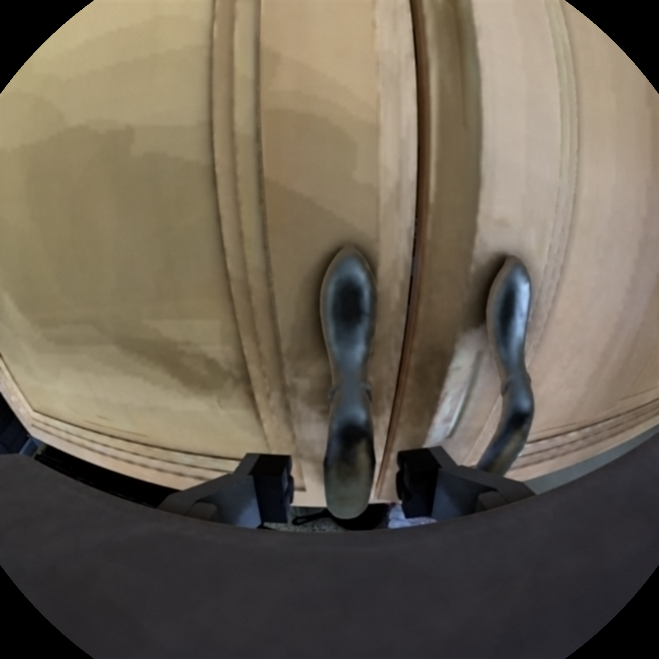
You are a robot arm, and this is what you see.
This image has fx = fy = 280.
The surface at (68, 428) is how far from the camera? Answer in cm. 14.0 centimeters.
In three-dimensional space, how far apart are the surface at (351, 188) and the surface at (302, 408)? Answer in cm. 7.5 centimeters.
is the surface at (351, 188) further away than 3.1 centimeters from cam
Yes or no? Yes.
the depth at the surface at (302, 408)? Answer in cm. 10.0 centimeters.
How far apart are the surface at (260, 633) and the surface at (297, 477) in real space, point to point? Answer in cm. 12.5 centimeters.
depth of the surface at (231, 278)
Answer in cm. 8.2 centimeters.
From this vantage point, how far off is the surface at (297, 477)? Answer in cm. 13.2 centimeters.
